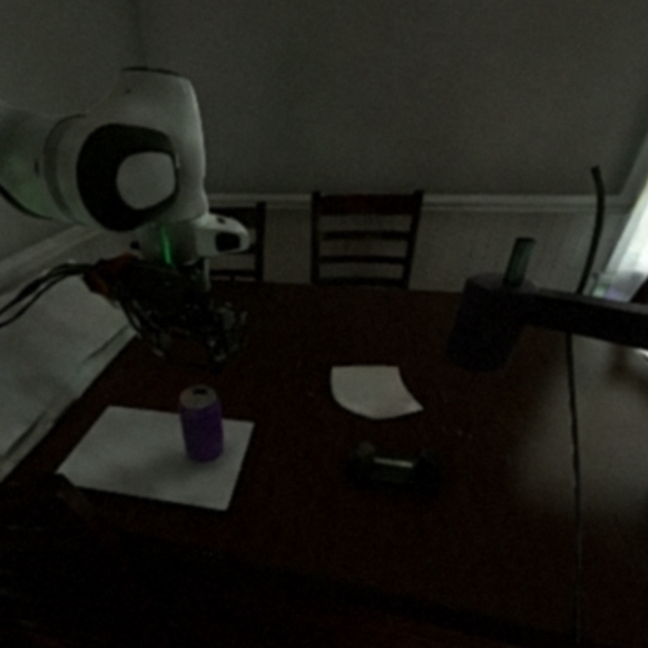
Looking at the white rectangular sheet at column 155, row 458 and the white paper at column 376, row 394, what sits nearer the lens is the white rectangular sheet.
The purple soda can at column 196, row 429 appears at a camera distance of 57.1cm.
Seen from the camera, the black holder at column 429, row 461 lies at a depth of 61.7cm.
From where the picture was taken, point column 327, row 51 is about 163.5cm away.
